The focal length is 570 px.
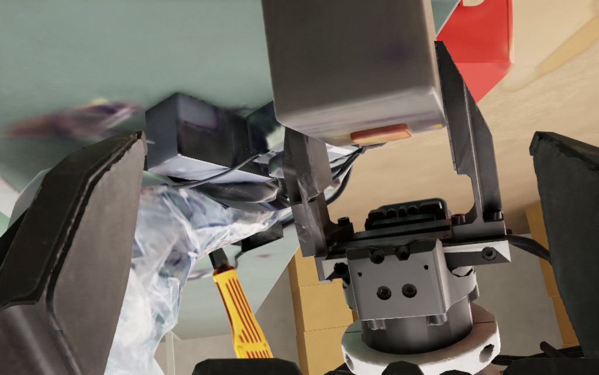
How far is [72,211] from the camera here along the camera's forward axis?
0.280 ft

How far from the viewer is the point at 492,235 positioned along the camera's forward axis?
0.227 metres

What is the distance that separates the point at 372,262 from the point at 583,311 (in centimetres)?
12.6

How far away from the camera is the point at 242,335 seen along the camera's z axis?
2.231 feet

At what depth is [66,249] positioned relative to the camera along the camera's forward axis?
81 mm

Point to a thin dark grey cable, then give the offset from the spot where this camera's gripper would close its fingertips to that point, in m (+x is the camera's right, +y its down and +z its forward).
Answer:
(209, 179), offset (-0.089, 0.003, 0.390)

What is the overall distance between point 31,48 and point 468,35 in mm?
915

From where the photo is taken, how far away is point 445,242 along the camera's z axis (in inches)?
9.14

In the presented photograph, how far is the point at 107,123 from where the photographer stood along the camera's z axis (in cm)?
52.5

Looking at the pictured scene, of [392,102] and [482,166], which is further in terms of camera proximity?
[482,166]

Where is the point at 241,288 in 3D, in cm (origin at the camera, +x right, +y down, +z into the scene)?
(-7.2, 12.5, 71.2)

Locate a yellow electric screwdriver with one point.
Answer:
(244, 326)

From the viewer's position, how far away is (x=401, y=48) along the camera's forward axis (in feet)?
0.602

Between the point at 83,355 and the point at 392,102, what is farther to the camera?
the point at 392,102

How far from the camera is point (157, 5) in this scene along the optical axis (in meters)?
0.370

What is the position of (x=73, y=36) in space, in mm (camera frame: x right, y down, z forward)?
(-154, -103, 390)

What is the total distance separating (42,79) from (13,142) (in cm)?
13.0

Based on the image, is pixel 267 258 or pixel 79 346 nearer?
pixel 79 346

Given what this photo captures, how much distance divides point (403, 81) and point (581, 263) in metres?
0.096
